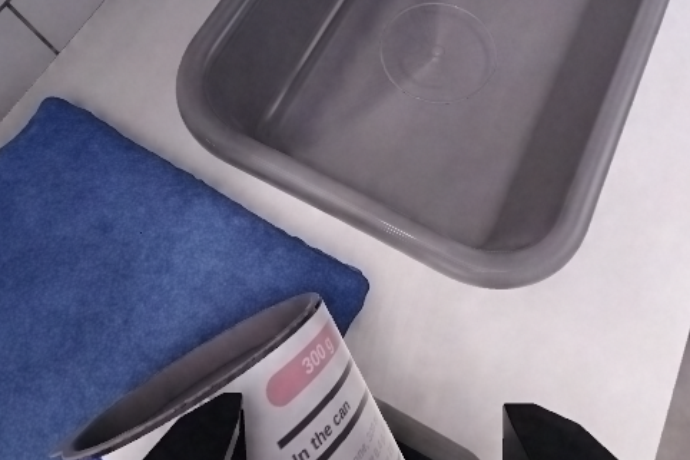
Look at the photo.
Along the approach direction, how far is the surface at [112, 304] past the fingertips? That'd be 77 millimeters.
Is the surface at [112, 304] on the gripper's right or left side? That's left.
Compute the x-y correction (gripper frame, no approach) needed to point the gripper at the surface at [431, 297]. The gripper should go 24 millimeters to the right and 14 millimeters down.
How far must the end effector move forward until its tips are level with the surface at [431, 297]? Roughly 94 millimeters ahead of the tips.
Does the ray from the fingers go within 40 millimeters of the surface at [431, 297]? yes
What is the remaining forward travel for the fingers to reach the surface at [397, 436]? Roughly 68 millimeters ahead of the tips.
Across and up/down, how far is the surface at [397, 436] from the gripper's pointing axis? The in-plane displacement from the gripper axis to the surface at [397, 436] amounts to 9 millimeters to the right and 50 millimeters down.
